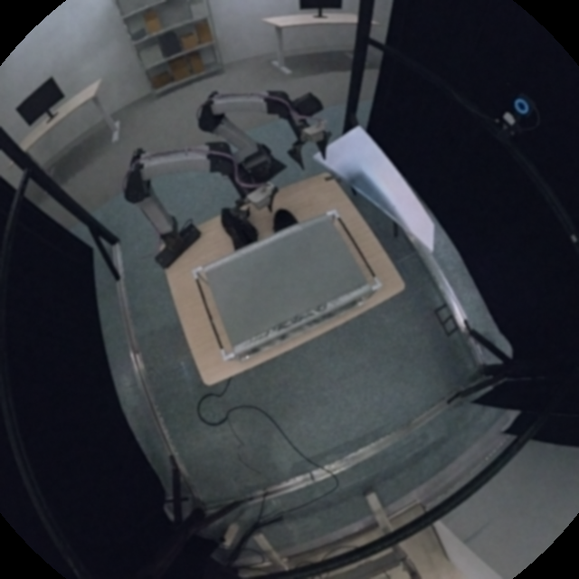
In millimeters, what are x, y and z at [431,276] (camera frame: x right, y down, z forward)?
(960, -88, 1511)

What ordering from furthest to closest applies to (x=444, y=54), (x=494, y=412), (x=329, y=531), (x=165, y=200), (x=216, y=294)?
(x=165, y=200) → (x=494, y=412) → (x=329, y=531) → (x=444, y=54) → (x=216, y=294)

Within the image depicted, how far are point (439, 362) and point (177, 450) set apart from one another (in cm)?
172.2

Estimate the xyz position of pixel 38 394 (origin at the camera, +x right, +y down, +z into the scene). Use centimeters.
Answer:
(-117.6, 49.4, 68.1)

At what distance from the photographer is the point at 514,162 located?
30.56 inches

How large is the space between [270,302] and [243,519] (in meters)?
1.47

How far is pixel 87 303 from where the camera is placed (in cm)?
138.8

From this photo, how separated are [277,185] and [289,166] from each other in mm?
212

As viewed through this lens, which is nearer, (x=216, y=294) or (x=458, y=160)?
(x=216, y=294)

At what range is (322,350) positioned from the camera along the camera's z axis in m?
1.40

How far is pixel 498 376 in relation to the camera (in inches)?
40.60

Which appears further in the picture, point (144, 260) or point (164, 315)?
point (144, 260)

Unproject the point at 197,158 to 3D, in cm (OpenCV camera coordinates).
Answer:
(-22.8, -32.5, 54.0)

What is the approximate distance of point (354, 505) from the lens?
43.14 inches

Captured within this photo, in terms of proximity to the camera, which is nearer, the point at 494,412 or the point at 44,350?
the point at 44,350

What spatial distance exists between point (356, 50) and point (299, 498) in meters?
2.72

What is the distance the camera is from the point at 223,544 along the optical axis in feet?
3.31

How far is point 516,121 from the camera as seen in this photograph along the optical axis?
0.51 metres

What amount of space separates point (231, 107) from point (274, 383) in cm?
132.3

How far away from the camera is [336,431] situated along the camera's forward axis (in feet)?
4.13

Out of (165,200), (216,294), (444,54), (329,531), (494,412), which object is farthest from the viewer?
(165,200)

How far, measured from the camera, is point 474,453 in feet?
3.69

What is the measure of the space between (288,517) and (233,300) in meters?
1.43
